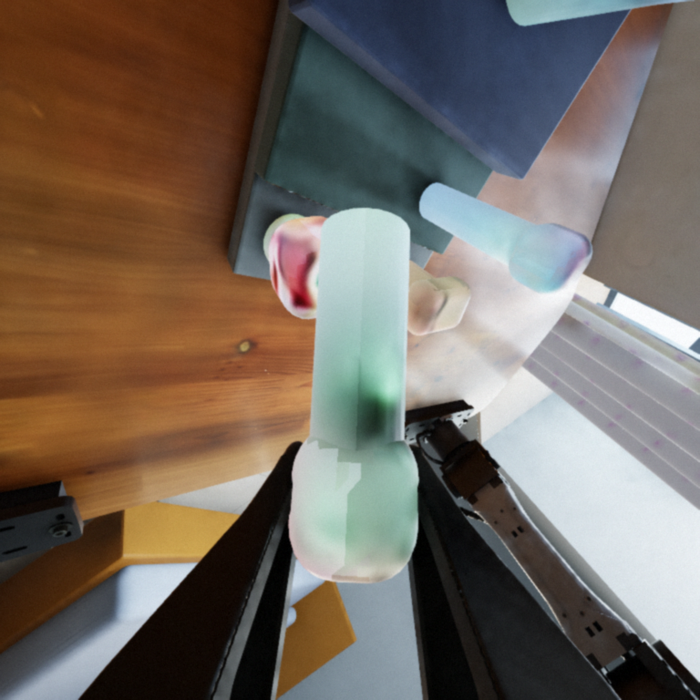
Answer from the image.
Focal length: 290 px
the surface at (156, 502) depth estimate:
145.0 cm
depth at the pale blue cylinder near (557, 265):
13.3 cm
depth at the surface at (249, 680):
6.8 cm
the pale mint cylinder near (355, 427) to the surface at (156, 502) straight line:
183.4 cm
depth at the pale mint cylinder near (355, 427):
7.5 cm
